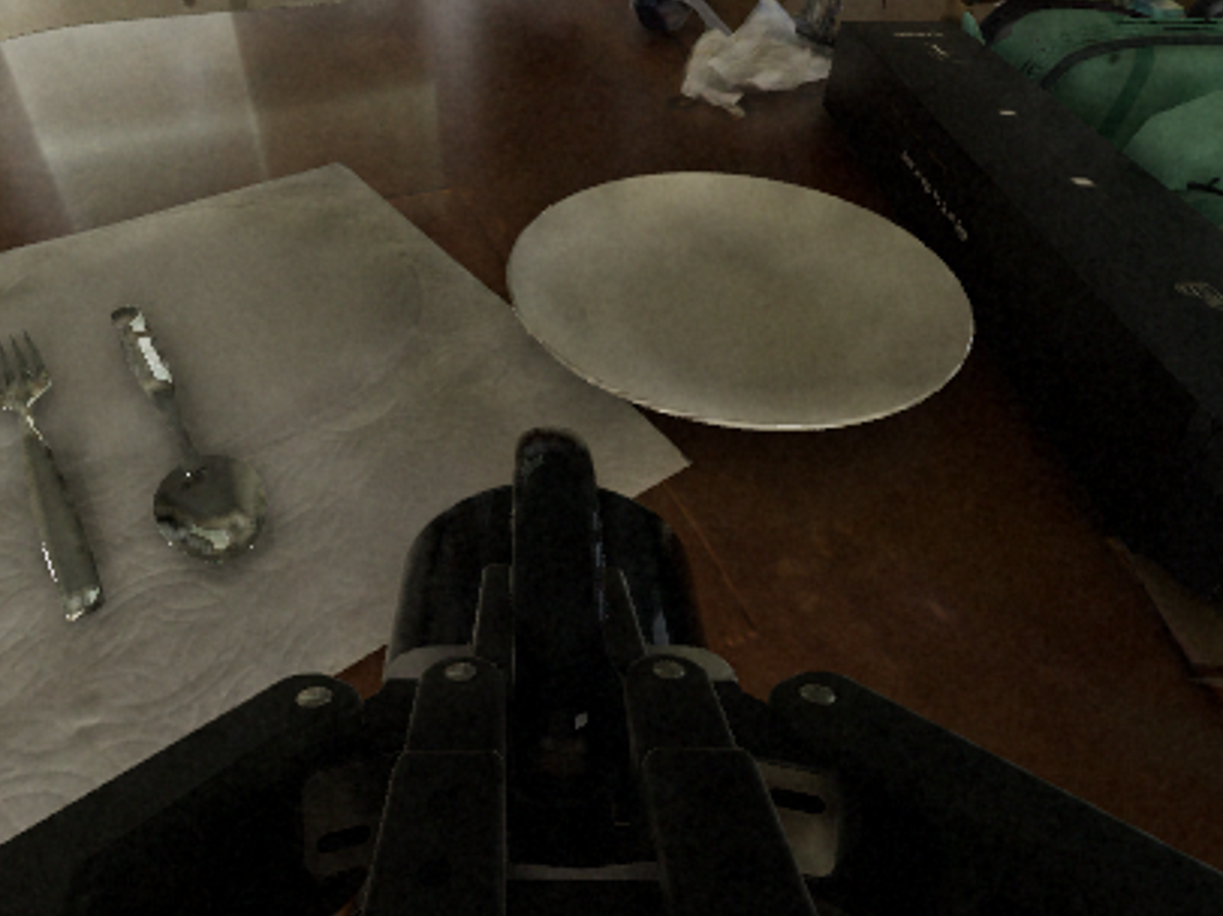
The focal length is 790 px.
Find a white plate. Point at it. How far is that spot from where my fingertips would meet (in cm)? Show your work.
Where the fingertips would meet: at (553, 617), depth ≈ 15.3 cm
White plate: at (631, 260), depth ≈ 43.8 cm
Ahead = object depth - fingertip depth = 43.8 - 15.3 = 28.5 cm
Right of the fingertips ≈ 5.3 cm
Down from the fingertips ≈ -10.6 cm
Distance = sqrt(ahead^2 + right^2 + down^2) = sqrt(28.5^2 + 5.3^2 + (-10.6)^2) = 30.9 cm
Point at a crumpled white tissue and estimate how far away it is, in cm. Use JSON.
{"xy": [748, 52], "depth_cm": 66.6}
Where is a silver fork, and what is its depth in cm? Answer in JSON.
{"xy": [67, 567], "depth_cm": 28.4}
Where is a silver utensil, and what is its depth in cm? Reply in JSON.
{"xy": [227, 507], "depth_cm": 30.8}
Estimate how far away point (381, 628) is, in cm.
26.9
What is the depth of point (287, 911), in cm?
9.6
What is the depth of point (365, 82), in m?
0.68
